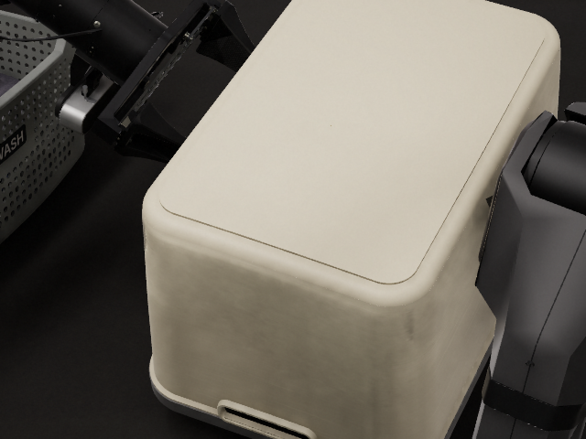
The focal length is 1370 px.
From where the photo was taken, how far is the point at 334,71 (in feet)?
3.346

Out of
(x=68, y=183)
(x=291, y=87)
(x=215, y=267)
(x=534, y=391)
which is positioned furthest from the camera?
(x=68, y=183)

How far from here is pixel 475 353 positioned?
105.5 centimetres

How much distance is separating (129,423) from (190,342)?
142 mm

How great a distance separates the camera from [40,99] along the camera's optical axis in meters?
1.277

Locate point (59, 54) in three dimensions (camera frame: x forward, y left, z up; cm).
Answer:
(127.8, 21.8, 15.4)

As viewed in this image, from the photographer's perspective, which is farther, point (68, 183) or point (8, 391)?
point (68, 183)

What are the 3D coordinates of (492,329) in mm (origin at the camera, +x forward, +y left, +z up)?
(1083, -158, -87)

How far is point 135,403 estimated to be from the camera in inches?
44.15

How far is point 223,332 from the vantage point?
3.183ft

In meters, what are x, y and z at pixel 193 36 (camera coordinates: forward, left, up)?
(1.106, 0.080, 0.148)

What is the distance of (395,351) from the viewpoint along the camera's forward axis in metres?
0.910

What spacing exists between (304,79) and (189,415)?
0.902 feet

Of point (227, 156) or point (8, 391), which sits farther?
point (8, 391)

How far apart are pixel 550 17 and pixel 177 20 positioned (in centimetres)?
74.4

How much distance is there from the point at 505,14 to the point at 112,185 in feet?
1.613

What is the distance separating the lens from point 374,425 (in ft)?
3.175

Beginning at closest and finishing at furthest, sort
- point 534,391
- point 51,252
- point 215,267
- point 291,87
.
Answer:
point 534,391 < point 215,267 < point 291,87 < point 51,252

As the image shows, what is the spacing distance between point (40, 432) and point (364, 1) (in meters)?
0.428

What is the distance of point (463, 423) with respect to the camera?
1107 millimetres

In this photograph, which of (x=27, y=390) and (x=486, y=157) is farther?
(x=27, y=390)

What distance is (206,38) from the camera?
3.669 ft

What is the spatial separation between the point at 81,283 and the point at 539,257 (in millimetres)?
731
